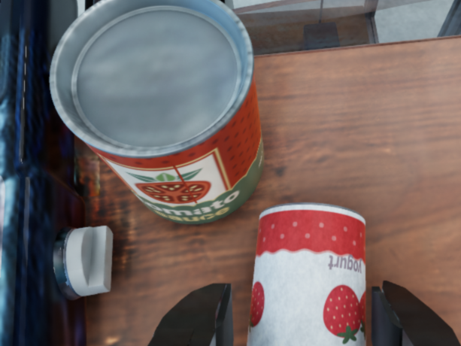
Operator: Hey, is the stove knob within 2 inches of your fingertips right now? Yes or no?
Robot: no
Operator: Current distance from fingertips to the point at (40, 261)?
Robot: ~3.9 inches
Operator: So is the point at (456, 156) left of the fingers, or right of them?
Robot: right
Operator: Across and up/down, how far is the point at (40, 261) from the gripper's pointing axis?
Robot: left 3.8 inches and up 0.8 inches
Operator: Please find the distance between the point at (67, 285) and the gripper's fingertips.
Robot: ~3.6 inches
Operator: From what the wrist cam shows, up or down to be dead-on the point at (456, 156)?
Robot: up
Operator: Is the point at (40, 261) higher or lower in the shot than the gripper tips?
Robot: higher
